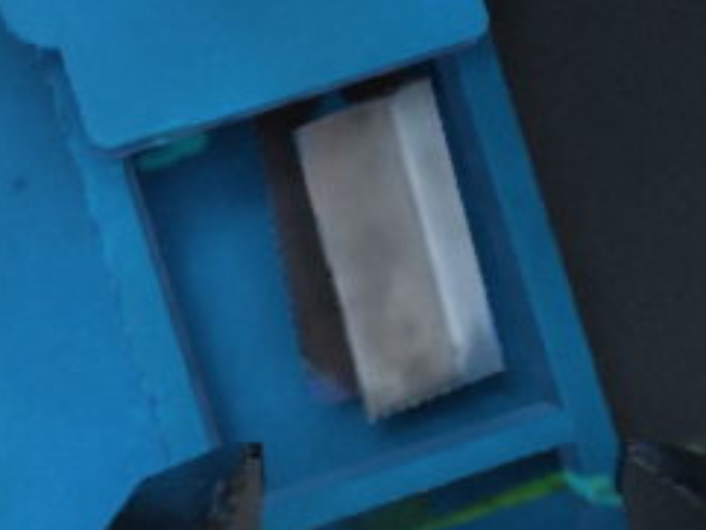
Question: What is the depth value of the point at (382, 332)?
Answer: Approximately 14 centimeters.

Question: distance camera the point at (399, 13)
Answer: The point at (399, 13) sits about 13 centimeters away.

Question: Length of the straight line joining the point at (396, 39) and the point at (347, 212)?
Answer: approx 2 centimeters

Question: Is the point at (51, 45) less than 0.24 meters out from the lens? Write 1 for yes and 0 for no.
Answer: 1

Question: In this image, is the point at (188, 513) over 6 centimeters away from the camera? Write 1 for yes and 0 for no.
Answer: 1

